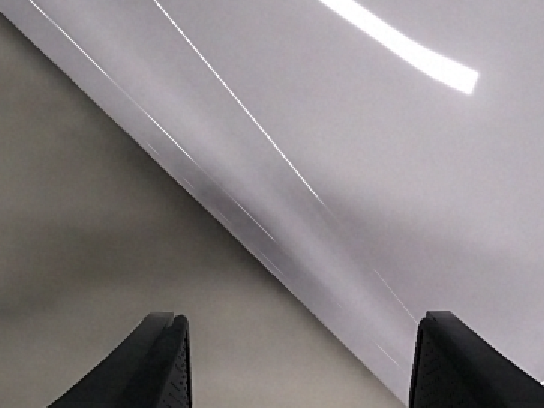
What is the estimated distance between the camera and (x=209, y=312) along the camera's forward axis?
0.161 metres

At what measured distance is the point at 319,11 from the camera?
0.137 m

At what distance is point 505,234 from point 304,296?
0.199 ft

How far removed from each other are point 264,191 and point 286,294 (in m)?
0.035

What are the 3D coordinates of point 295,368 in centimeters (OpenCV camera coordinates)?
(0.7, 4.4, 17.6)

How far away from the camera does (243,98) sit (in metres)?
0.140

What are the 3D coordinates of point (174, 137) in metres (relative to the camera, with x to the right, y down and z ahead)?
(-0.018, -0.012, 0.128)

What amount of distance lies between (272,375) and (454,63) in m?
0.090

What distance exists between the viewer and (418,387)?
116mm

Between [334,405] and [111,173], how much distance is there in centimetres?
9.4

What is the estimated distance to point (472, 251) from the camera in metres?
0.172

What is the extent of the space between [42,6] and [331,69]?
5.8cm

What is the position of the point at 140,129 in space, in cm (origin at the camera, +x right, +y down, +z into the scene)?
(-2.4, -1.3, 12.5)

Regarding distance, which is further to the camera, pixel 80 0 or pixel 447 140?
pixel 447 140

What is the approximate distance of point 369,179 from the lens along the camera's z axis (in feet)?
0.510

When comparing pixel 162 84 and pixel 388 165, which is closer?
pixel 162 84

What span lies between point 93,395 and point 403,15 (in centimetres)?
10.0

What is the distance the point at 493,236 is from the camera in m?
0.173

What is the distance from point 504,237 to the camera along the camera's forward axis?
17.4 centimetres

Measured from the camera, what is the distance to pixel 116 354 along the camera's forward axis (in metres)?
0.099
